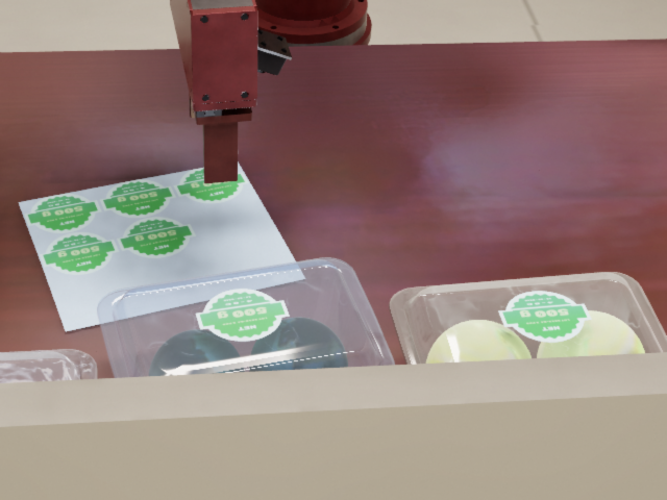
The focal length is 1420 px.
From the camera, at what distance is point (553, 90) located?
128.1 cm

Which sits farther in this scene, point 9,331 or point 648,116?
point 648,116

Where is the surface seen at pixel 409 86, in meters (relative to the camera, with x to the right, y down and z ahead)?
(0.068, -0.146, 1.274)

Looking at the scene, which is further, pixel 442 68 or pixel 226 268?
pixel 442 68

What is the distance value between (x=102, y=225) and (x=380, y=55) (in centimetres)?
34.9

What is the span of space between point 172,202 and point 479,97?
0.31 metres

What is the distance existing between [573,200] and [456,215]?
0.327 feet

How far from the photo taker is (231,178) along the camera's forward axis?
3.320ft

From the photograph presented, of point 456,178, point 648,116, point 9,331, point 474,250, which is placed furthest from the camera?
point 648,116

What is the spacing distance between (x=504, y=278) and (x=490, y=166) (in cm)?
14.5

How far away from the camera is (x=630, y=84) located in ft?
4.25

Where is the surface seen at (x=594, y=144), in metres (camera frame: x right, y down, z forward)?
(0.223, -0.090, 1.217)

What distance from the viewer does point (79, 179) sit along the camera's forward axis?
114.5 centimetres

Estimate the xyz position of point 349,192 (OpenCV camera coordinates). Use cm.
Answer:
(1.3, -4.7, 114.8)

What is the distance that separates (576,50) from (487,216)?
28.1cm

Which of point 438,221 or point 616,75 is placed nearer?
point 438,221

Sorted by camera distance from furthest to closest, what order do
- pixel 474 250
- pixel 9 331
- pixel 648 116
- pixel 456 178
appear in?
1. pixel 648 116
2. pixel 456 178
3. pixel 474 250
4. pixel 9 331

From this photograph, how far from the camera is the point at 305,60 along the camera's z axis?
4.268 ft

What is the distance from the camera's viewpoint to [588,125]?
4.065ft

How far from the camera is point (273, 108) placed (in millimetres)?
1237

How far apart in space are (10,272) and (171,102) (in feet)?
0.83

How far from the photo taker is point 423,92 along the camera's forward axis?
49.95 inches

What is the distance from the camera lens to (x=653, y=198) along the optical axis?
1.16 meters
